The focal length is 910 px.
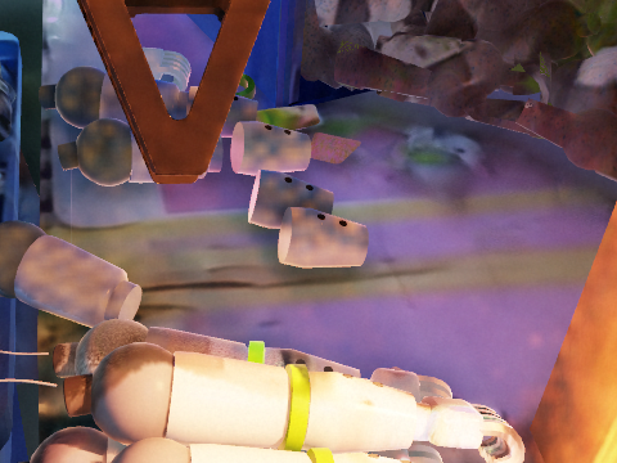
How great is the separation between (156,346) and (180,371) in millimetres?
15

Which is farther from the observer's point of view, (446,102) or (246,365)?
(446,102)

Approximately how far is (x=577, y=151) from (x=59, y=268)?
306 mm

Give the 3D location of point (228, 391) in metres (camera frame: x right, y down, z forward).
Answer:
(-0.029, 0.057, 0.322)

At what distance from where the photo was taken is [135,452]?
302 mm

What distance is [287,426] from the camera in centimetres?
32.9

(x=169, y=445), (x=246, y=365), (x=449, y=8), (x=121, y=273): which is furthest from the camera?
(x=449, y=8)

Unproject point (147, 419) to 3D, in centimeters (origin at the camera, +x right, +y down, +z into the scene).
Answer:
(-5.6, 6.6, 31.5)

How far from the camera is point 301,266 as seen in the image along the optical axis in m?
0.460

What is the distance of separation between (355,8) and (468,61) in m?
0.079

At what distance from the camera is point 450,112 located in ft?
1.864

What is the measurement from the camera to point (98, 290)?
403 millimetres

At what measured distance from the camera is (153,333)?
378 millimetres

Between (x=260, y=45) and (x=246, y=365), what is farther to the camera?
(x=260, y=45)

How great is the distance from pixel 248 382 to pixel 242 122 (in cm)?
22.0

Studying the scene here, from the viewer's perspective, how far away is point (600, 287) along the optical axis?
336 mm

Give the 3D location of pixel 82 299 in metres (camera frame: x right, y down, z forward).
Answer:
(-0.101, 0.030, 0.403)

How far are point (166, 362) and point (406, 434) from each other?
0.092 metres

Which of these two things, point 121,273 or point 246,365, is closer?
point 246,365

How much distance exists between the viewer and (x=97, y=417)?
1.048 feet

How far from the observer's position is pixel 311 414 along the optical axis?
1.076 ft

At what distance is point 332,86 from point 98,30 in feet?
1.196

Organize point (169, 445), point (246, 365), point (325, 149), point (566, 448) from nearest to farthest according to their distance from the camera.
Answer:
point (169, 445) → point (246, 365) → point (566, 448) → point (325, 149)
